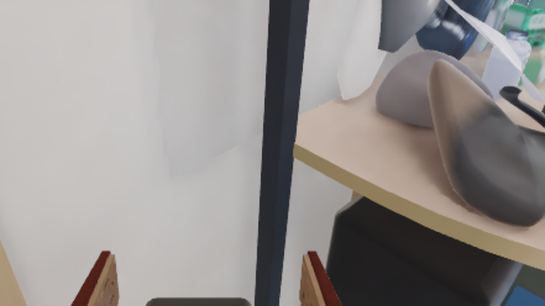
Prompt: What's the sideways correction so the jaws line up with the spot at (466,135)? (in mm)
Response: right: 281

Prompt: The spot at (447,82) on the left side of the tool? Write 1 for yes and 0 for no.
Response: 0

Prompt: image from the wrist: is it up or down to get on the spot at (447,82)
Response: up

Prompt: What forward advance puts the fingertips level with the spot at (447,82)? (in mm) Just the number.
Response: 326

